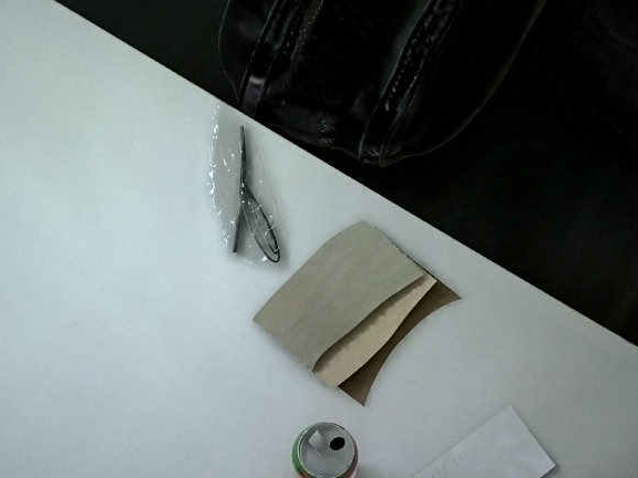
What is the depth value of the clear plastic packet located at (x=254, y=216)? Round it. approximately 1.8 metres
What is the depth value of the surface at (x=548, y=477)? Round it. approximately 1.7 metres
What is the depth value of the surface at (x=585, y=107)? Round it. approximately 2.1 metres
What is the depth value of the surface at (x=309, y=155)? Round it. approximately 1.9 metres
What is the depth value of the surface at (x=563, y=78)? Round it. approximately 2.1 metres
